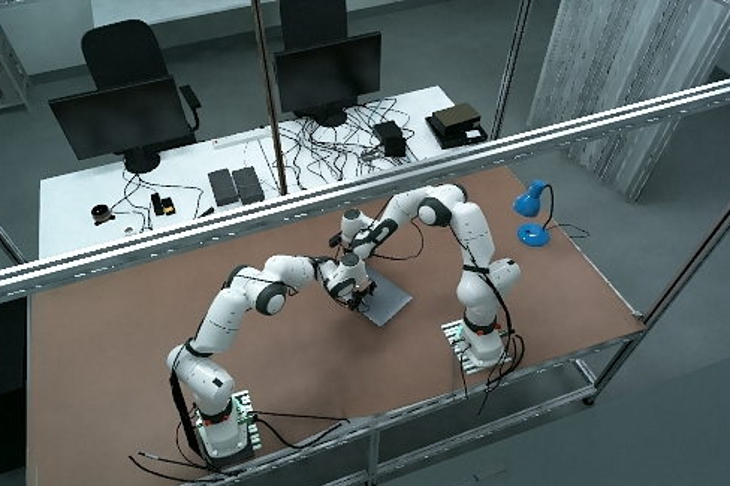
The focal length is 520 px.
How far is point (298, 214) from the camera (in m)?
1.004
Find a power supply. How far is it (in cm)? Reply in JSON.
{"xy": [223, 177], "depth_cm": 276.0}
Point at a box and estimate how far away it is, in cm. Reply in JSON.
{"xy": [465, 112], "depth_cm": 293.6}
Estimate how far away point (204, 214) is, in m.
2.629
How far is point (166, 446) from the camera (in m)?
1.898
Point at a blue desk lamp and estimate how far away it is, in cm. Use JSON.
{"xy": [525, 207], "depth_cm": 222.8}
